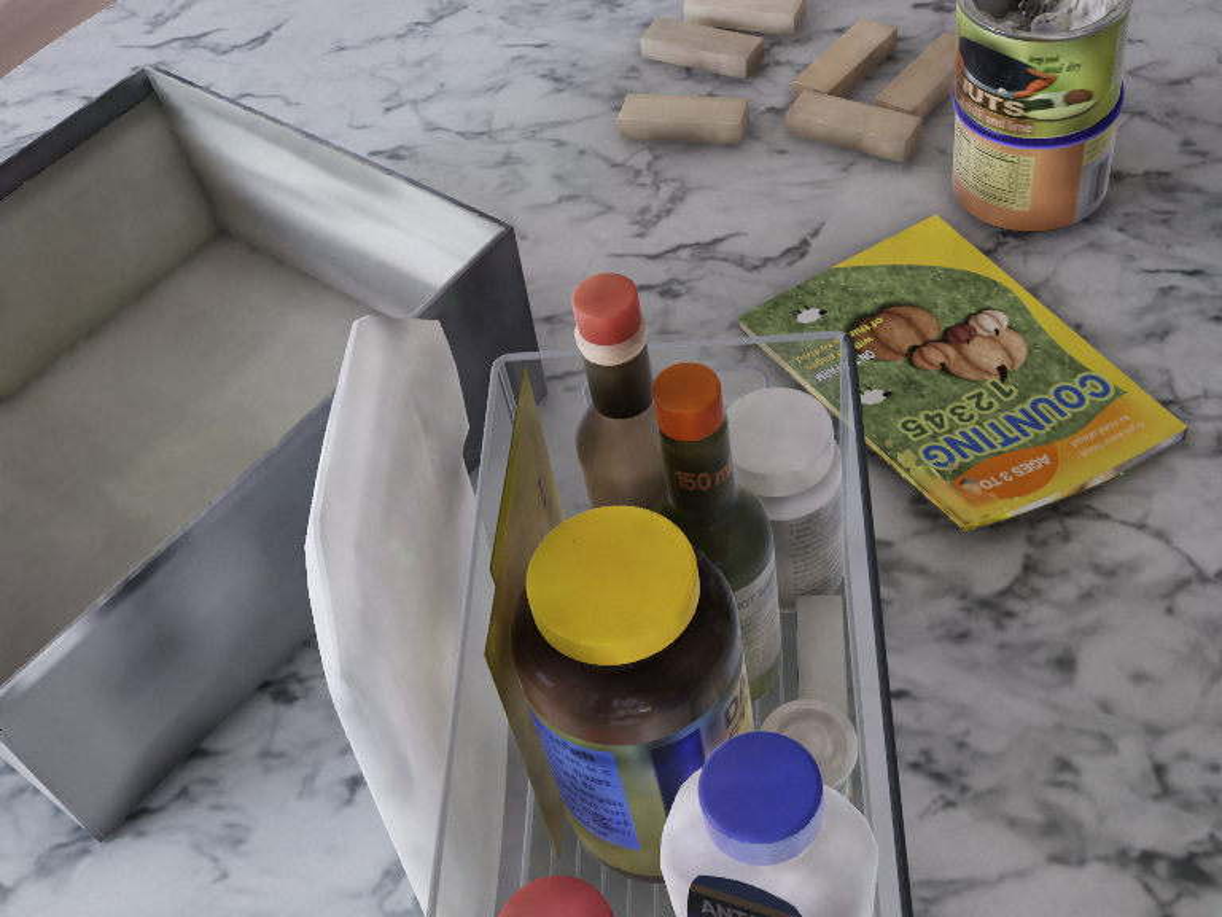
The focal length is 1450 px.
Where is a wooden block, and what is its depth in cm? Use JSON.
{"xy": [896, 126], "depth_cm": 83.4}
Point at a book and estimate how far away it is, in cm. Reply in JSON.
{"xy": [1011, 381], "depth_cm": 70.6}
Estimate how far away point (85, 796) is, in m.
0.60
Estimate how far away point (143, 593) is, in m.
0.57
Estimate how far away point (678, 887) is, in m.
0.48
